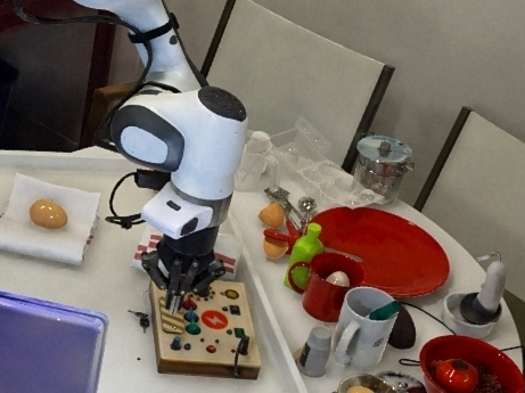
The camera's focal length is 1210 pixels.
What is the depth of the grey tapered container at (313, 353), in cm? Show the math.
Physical size ≈ 7.8 cm
Edges: (309, 376), (319, 327)
Apparent size = √((319 − 309)² + (376 − 327)²) = 50 px
Depth = focal length × physical size / apparent size = 1210 × 7.8 / 50 = 188.8 cm
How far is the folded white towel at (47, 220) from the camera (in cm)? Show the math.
Physical size ≈ 15.1 cm
Edges: (3, 209), (94, 232)
Apparent size = √((94 − 3)² + (232 − 209)²) = 94 px
Depth = focal length × physical size / apparent size = 1210 × 15.1 / 94 = 194.4 cm
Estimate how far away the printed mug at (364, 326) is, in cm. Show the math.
Physical size ≈ 12.5 cm
Edges: (353, 366), (376, 288)
Apparent size = √((376 − 353)² + (366 − 288)²) = 81 px
Depth = focal length × physical size / apparent size = 1210 × 12.5 / 81 = 186.7 cm
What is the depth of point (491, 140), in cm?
255.0
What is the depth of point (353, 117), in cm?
273.1
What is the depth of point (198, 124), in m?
1.564
